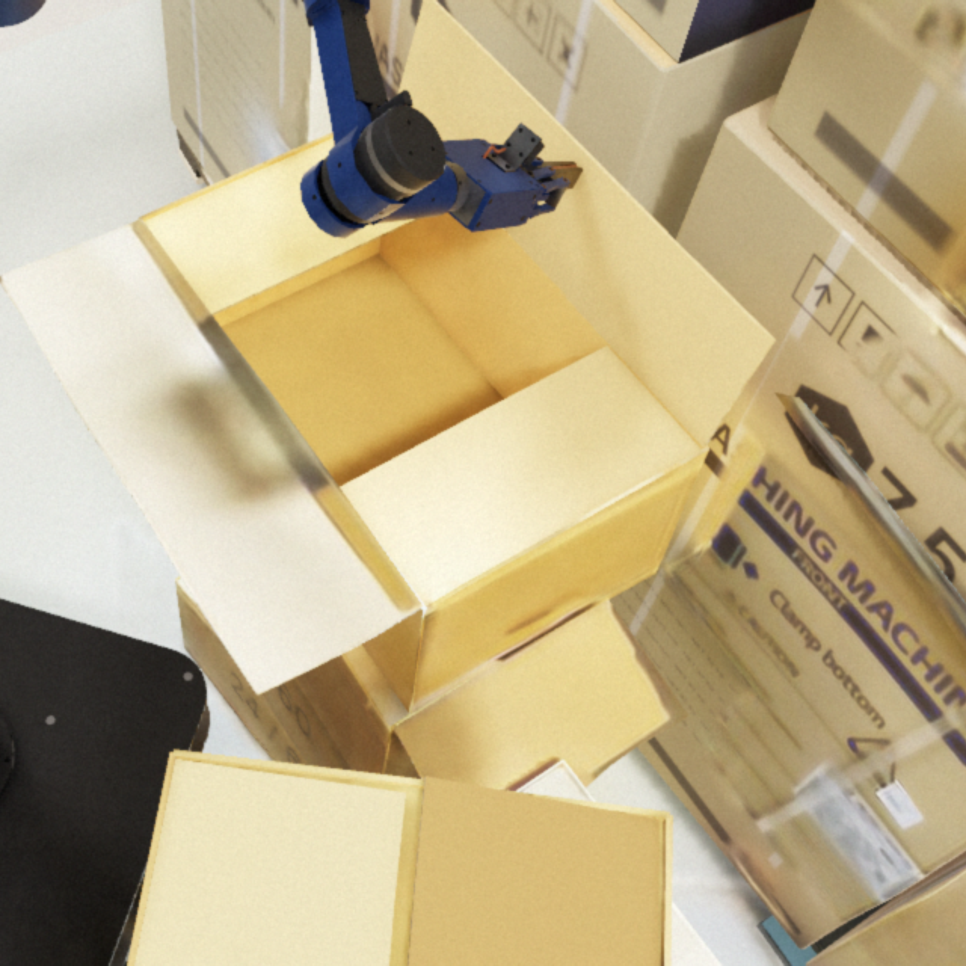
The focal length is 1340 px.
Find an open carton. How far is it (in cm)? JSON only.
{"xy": [341, 458], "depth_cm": 156.5}
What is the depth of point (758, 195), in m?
1.245
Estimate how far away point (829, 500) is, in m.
1.357
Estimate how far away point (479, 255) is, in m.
1.501
